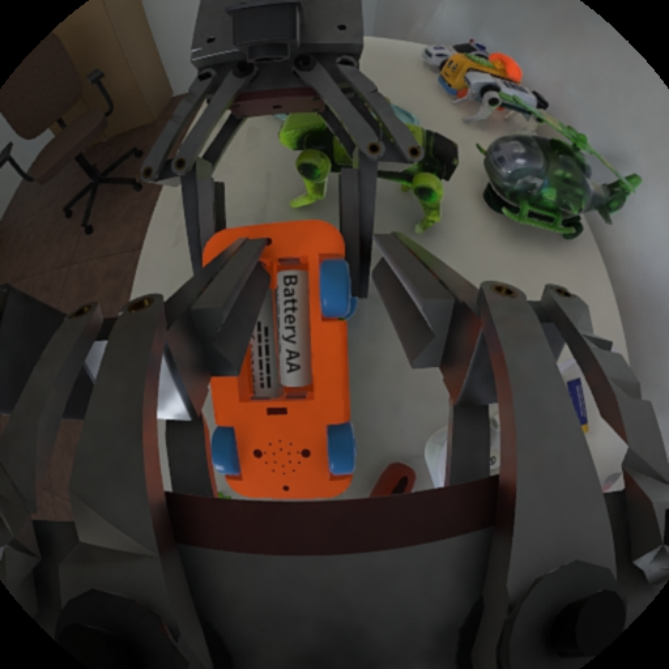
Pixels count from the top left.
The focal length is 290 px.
Input: Is the green toy helicopter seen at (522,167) left or right of the gripper, and by how much?
a. 16.3 centimetres to the right
b. 16.3 centimetres to the left
Output: a
Input: Closer to the TCP: pixel (194,250) or pixel (434,195)?
a. pixel (194,250)
b. pixel (434,195)
Output: a
Input: distance from fingertips to pixel (327,22)?
a. 11.7 centimetres
b. 5.4 centimetres
c. 3.7 centimetres
d. 8.0 centimetres
Output: a
Input: Looking down the gripper's axis, how far ahead of the tips is the green toy helicopter?
a. 9.1 centimetres
b. 5.0 centimetres
Output: a
